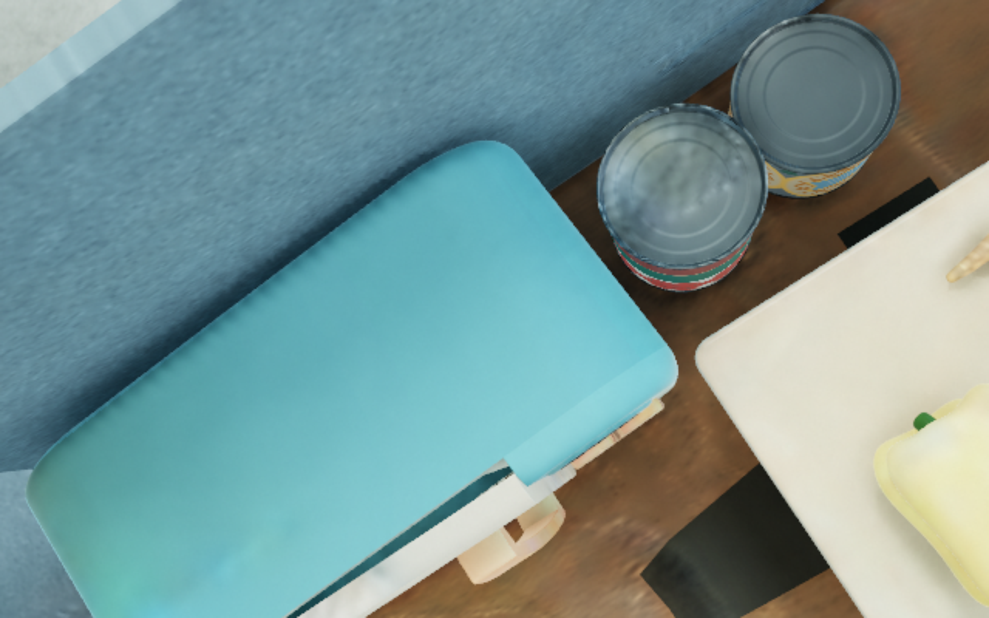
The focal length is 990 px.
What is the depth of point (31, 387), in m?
0.32
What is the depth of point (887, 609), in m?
0.33
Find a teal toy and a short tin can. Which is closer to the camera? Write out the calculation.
Teal toy: pixel (354, 487), depth ≈ 31.1 cm
Short tin can: pixel (805, 84), depth ≈ 39.3 cm
Compare the depths: 31.1 < 39.3
Answer: teal toy
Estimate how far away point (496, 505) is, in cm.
30.4
